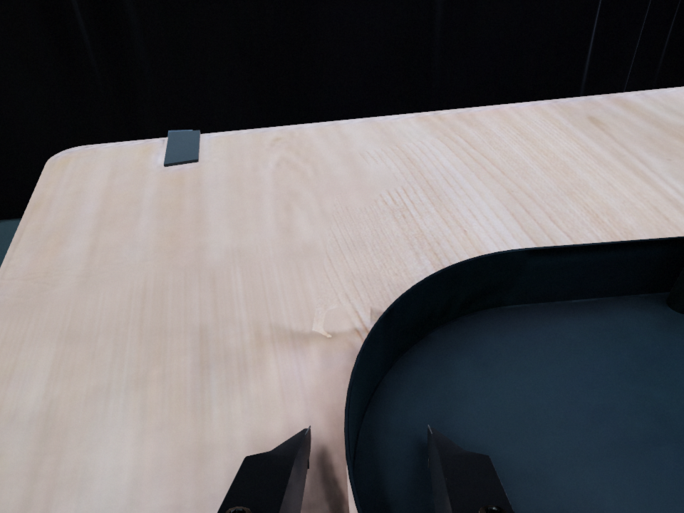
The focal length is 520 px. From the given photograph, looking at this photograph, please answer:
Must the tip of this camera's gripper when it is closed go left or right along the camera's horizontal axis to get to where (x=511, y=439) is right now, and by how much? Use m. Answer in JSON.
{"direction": "right", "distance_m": 0.046}

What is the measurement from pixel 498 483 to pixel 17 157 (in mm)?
1490

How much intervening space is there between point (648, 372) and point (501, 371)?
0.176ft

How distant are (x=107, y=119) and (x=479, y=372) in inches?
52.58

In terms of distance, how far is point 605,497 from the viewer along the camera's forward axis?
14.8 centimetres

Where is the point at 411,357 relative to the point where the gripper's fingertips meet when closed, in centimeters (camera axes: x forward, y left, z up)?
(2.9, -1.8, 1.8)

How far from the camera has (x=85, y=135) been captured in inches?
51.59

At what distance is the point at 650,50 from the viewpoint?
1.335 m

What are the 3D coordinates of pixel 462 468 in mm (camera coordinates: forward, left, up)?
(121, -28, -50)

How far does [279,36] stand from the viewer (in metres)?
1.184

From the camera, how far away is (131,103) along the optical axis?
4.245ft

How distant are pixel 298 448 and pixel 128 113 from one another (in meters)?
1.325

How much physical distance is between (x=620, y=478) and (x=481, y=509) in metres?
0.083

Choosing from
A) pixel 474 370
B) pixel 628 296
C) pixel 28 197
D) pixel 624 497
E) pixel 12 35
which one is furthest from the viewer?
pixel 28 197

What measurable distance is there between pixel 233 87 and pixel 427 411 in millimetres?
1264

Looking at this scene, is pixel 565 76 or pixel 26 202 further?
pixel 26 202

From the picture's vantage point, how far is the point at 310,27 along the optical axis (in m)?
1.212

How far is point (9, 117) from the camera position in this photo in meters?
1.272

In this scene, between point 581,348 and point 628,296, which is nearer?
point 581,348

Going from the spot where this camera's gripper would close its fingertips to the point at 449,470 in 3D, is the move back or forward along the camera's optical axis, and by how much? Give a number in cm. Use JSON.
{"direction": "back", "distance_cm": 4.4}

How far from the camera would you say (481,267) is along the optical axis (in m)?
0.195

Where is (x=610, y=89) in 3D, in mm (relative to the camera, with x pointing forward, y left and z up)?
(1297, -686, 427)

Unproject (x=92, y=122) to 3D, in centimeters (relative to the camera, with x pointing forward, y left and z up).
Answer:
(130.7, 60.5, 32.7)

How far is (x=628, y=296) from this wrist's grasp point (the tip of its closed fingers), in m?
0.130

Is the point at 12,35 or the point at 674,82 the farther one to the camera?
the point at 674,82

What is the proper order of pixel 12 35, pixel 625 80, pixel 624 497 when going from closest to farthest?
pixel 624 497 → pixel 12 35 → pixel 625 80

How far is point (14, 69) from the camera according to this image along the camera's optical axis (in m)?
1.226
